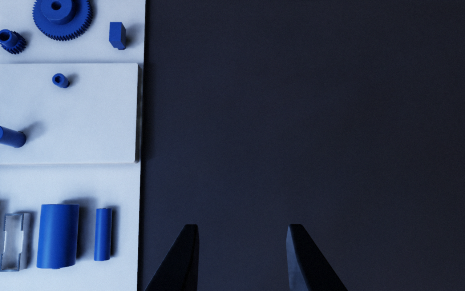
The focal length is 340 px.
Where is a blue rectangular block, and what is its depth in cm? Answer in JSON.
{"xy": [117, 36], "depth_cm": 35.5}
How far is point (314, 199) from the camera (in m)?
0.365
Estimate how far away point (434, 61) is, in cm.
39.2
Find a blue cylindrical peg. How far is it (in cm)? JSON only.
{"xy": [6, 136], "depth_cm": 31.8}
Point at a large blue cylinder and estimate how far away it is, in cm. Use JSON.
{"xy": [55, 227], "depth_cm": 31.7}
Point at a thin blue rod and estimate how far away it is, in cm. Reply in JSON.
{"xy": [104, 220], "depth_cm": 33.7}
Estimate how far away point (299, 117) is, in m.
0.379
